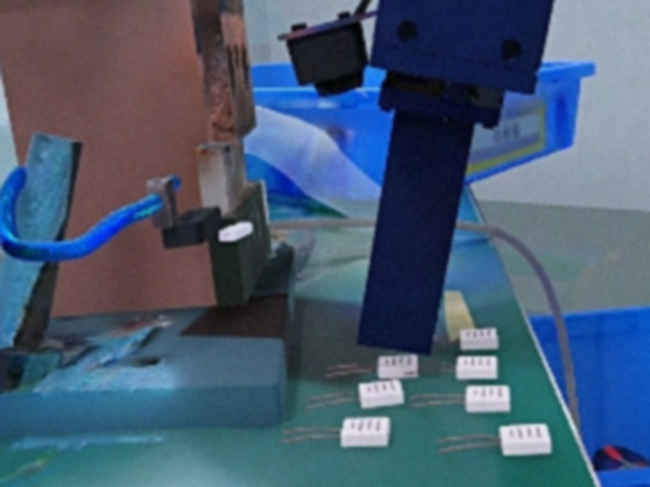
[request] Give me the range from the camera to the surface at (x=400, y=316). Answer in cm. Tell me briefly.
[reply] The surface at (x=400, y=316) lies at roughly 29.0cm from the camera.
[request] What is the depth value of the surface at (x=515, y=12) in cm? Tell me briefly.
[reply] From the viewpoint of this photo, the surface at (x=515, y=12) is 20.2cm away.
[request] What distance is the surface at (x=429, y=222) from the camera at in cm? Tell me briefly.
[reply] The camera sees the surface at (x=429, y=222) at a depth of 27.7cm.
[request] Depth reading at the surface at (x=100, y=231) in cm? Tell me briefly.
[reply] The surface at (x=100, y=231) is at a depth of 26.7cm.
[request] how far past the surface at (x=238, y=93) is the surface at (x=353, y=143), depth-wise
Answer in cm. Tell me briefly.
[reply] Relative to the camera, the surface at (x=353, y=143) is deeper than the surface at (x=238, y=93) by 22.9cm.
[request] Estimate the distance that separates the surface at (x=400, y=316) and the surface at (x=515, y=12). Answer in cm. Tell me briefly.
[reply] The straight-line distance between the surface at (x=400, y=316) and the surface at (x=515, y=12) is 12.3cm.
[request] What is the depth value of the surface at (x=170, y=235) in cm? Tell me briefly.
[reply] The camera is separated from the surface at (x=170, y=235) by 30.2cm.
